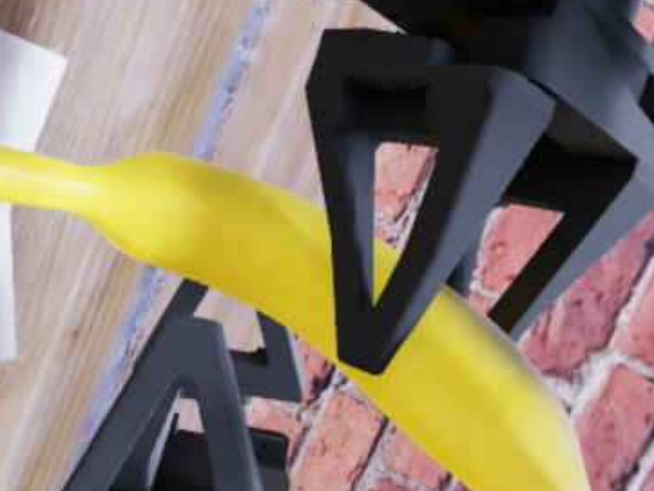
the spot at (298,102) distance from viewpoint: 25.8 inches
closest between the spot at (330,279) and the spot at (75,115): the spot at (330,279)
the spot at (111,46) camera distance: 17.1 inches
